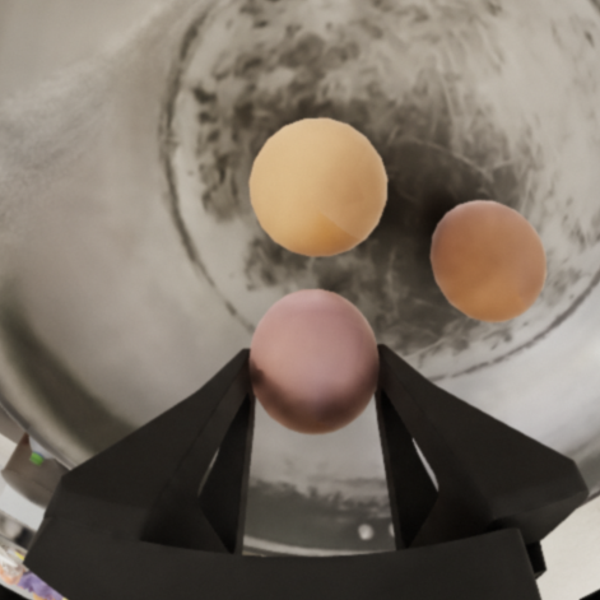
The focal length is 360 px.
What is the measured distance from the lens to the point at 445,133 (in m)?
0.12

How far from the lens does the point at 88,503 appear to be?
0.04 m

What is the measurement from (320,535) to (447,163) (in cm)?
17.6

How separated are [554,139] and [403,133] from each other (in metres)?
0.07

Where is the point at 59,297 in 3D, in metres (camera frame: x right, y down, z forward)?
(-0.088, 0.000, 0.111)

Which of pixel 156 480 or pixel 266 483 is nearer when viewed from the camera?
pixel 156 480

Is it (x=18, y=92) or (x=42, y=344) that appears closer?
(x=18, y=92)

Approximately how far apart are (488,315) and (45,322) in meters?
0.15

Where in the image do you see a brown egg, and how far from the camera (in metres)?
(312, 389), 0.091 metres

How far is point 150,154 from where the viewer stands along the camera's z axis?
0.412 ft

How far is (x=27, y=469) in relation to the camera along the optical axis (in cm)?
71.9

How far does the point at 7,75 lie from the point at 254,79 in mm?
86

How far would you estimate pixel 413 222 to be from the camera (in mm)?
142

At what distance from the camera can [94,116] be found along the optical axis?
103 mm

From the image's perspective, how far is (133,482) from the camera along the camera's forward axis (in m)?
0.05

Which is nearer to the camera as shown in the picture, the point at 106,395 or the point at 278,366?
the point at 278,366

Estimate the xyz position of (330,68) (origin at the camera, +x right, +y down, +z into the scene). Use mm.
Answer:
(11, -83, 110)

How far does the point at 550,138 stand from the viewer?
0.384 ft
